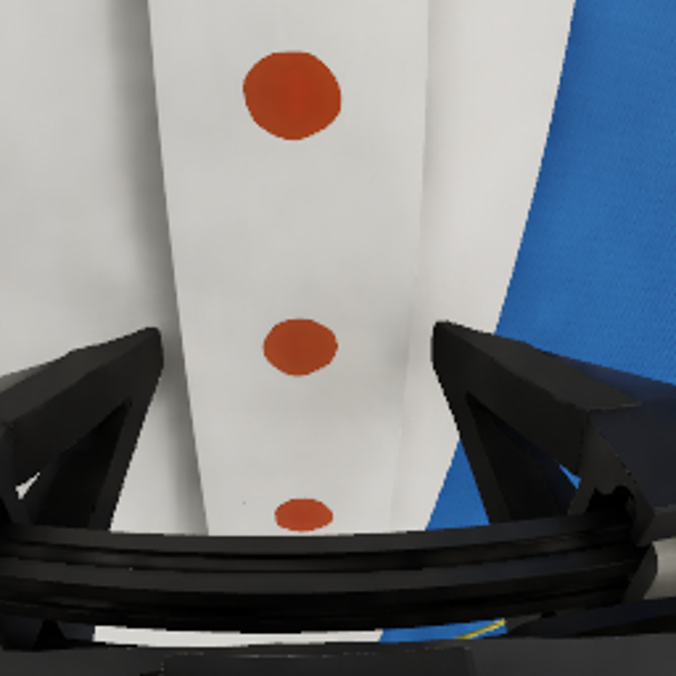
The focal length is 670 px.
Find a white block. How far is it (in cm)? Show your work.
Position in the image: (270, 99)
Opposite edges: (166, 196), (421, 187)
Size in the image = √((421 - 166)² + (196 - 187)²) = 255 px
True size ≈ 5.4 cm
Distance = focal length · true size / size in the image = 670 · 5.4 / 255 = 14.2 cm
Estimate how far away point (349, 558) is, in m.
0.081
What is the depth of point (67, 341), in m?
0.178
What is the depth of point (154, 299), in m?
0.171
